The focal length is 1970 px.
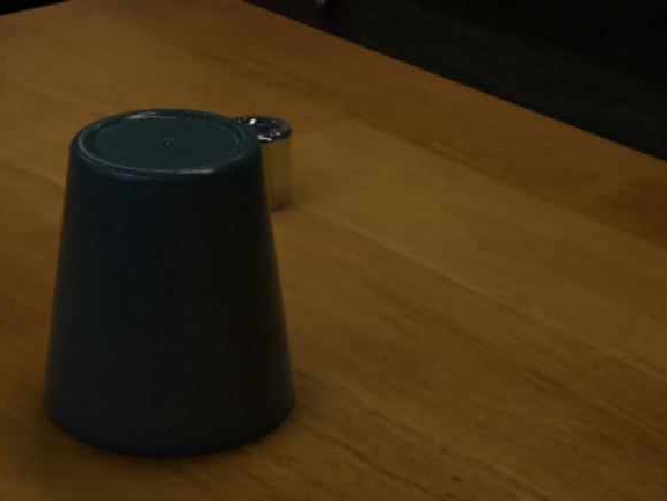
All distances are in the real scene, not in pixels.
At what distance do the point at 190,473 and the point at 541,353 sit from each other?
133 mm

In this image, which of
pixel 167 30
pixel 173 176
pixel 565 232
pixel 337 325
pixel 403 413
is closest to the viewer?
pixel 173 176

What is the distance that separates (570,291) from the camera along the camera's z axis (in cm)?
67.7

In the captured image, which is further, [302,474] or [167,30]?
[167,30]

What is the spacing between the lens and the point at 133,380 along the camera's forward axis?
562mm

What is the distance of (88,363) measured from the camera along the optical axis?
1.860ft

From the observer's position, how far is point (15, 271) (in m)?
0.683

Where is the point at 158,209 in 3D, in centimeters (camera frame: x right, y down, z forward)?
(-4.9, -1.1, 54.7)

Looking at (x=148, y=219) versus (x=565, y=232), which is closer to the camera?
(x=148, y=219)

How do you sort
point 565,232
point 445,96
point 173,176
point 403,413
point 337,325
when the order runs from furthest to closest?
point 445,96, point 565,232, point 337,325, point 403,413, point 173,176

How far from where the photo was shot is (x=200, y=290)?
55.6cm

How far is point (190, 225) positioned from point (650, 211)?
9.82 inches

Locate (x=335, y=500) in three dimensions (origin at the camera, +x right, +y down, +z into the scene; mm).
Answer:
(0, 70, 550)

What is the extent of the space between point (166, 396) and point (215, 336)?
2.2cm

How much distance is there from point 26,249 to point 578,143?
0.238 meters

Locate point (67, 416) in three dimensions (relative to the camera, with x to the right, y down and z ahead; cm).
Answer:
(-7.8, 4.9, 57.7)

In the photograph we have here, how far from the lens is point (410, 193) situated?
0.755 meters

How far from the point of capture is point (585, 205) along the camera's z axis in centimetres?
74.6

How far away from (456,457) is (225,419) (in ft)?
0.223

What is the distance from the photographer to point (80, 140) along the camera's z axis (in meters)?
0.567

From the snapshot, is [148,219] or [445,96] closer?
[148,219]

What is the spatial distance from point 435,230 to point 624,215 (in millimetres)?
73

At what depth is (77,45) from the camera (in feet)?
2.980
